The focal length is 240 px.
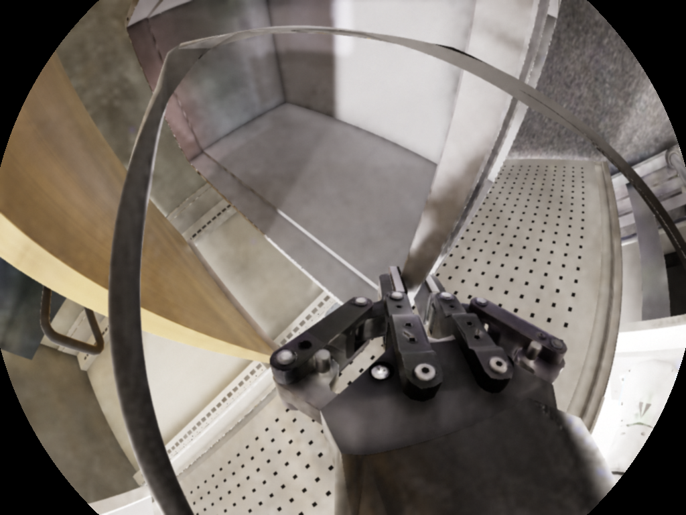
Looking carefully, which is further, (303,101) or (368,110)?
(303,101)

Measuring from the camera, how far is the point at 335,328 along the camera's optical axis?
95mm

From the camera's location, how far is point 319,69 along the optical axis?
425 millimetres

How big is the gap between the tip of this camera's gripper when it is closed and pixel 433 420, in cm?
11.3

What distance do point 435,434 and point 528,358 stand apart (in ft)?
0.201

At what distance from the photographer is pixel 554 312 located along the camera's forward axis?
34.0cm

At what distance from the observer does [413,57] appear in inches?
11.25

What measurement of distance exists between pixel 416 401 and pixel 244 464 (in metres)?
0.610

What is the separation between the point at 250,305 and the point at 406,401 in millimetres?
725

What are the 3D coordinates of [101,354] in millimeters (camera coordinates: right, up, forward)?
(-974, -391, 582)

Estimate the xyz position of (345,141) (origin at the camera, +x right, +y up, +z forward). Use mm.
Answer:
(5, 238, 462)

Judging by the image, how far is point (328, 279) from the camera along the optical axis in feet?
1.040

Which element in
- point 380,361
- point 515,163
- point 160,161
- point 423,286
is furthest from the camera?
point 515,163

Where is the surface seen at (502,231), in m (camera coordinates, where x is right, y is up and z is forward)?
(0.445, 0.074, 0.578)

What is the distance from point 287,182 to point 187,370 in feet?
2.152

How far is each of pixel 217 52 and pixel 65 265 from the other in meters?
0.539

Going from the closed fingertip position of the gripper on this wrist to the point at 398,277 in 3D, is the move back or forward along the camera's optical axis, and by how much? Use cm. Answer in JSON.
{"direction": "back", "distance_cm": 2.0}

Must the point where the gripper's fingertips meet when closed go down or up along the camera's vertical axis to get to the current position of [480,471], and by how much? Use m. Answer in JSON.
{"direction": "down", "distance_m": 0.020}

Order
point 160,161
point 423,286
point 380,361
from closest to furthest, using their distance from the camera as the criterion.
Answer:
point 380,361
point 423,286
point 160,161

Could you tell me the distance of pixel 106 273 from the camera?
12.3 centimetres

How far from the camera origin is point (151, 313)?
16.2 cm

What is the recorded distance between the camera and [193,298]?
32.8cm

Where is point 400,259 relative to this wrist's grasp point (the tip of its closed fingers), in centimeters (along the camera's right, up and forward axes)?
(3.4, 1.2, 15.8)

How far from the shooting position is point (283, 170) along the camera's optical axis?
424 mm

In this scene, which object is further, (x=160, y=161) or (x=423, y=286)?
(x=160, y=161)

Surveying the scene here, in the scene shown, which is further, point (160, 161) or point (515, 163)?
point (515, 163)

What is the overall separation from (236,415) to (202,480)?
0.234 meters
